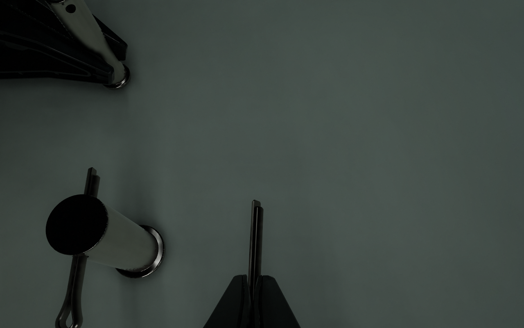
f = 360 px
> Should the TCP slide left or right to align with the cotter pin at (73, 301)?
left
> Should you shift left or right to be lined up with the silver metal pin at (102, 228)?
left
> Wrist camera view: which way, up or down, to aim the gripper at the cotter pin at (73, 301)?
down
